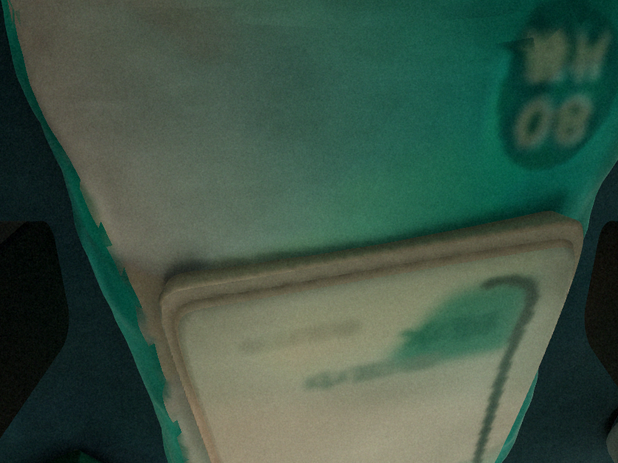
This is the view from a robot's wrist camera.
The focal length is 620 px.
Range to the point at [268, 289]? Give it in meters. Around 0.09 m.
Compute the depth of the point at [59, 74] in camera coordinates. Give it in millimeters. Around 71 mm.
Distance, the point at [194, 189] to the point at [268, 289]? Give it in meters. Around 0.02 m.
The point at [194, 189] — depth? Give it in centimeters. Around 8 cm.
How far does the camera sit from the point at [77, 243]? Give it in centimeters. Around 14 cm.
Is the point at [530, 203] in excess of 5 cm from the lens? Yep.
